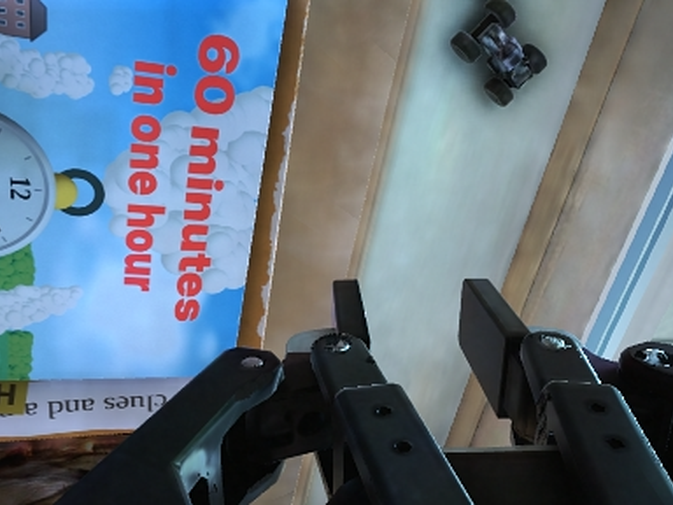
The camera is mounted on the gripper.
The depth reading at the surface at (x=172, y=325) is 27.8cm.
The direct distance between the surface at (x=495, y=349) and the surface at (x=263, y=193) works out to 15.9cm.
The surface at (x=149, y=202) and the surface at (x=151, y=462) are 17.6cm apart.
